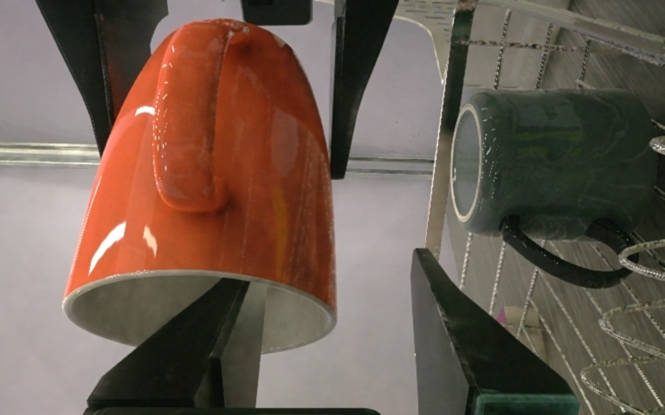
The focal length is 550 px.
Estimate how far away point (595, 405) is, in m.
0.39
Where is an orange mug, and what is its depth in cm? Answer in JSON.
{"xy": [257, 199], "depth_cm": 15.0}
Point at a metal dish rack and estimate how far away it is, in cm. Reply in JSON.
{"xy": [641, 49], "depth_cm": 15.3}
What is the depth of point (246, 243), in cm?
14.2
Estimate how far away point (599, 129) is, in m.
0.28
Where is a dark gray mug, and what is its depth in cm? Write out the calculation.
Position in the image: (604, 135)
Edges: (451, 188), (653, 188)
Span in pixels = 653 - 451 = 202 px
Physical span ≈ 11.1 cm
Distance = focal length * physical span / span in pixels = 550 * 11.1 / 202 = 30.2 cm
